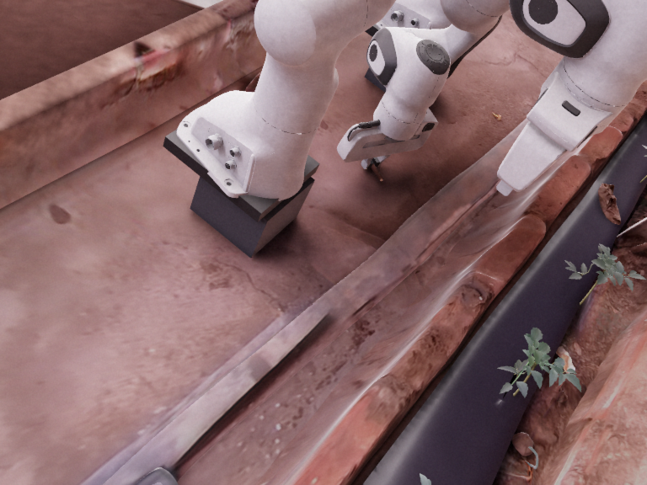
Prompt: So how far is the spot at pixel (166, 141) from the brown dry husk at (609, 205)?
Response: The distance is about 0.88 m.

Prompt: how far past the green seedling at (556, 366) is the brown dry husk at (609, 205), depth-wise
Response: It's 0.42 m deeper.

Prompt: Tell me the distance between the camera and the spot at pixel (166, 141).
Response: I'd estimate 1.15 m.

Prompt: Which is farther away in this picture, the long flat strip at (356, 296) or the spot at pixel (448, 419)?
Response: The long flat strip at (356, 296), by depth.

